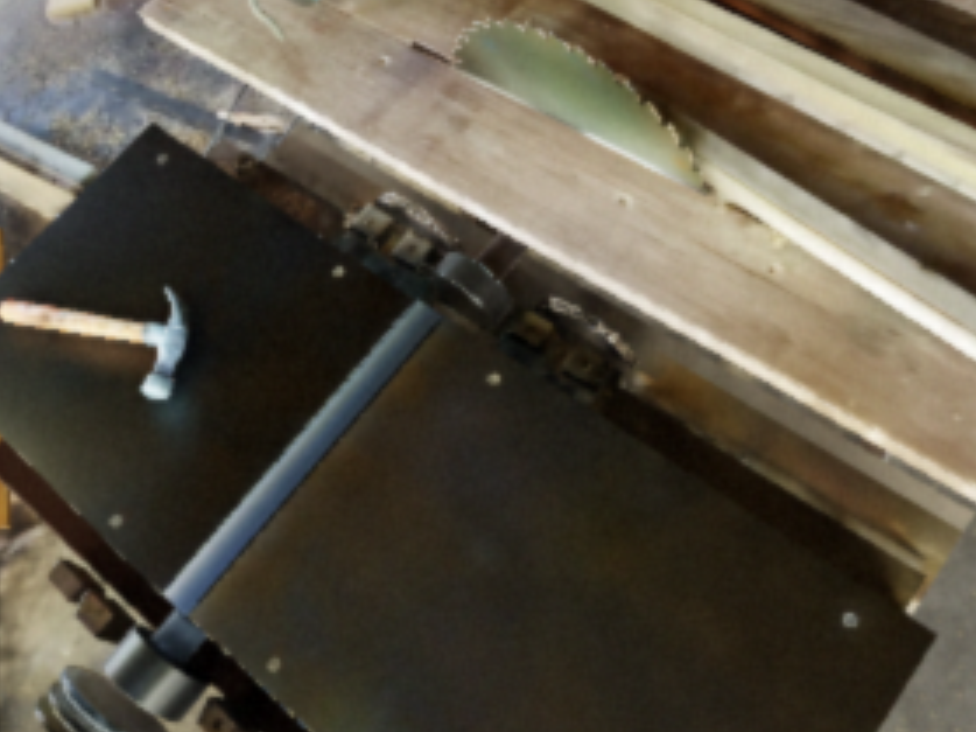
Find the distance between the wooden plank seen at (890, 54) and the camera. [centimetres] roughly 107.2 cm
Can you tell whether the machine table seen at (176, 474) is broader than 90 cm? nope
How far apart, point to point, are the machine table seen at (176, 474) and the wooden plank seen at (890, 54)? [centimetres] roughly 89.3 cm
